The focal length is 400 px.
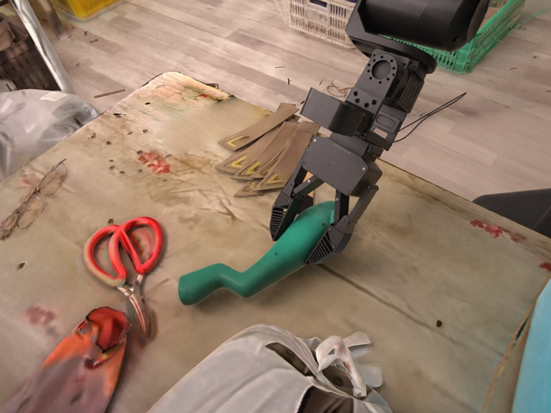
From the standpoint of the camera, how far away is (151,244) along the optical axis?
0.57m

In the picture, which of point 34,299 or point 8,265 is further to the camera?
point 8,265

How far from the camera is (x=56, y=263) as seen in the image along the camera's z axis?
0.57 metres

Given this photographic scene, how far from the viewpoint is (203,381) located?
1.167 feet

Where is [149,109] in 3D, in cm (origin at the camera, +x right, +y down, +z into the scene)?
(-23.9, -18.5, 76.4)

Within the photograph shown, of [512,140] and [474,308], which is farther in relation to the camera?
[512,140]

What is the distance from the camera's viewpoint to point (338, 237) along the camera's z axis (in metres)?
0.48

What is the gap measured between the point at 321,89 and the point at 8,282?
132.2cm

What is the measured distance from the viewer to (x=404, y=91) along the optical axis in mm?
450

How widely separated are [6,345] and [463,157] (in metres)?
1.32

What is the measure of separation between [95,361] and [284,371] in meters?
0.25

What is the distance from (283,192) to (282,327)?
0.17 meters

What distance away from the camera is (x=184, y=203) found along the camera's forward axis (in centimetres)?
61.8

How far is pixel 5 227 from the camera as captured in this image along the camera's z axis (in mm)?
611

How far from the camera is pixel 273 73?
1.70 m

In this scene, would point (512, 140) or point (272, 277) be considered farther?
point (512, 140)

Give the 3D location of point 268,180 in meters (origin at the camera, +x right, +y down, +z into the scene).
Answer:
(-0.010, -0.040, 0.622)
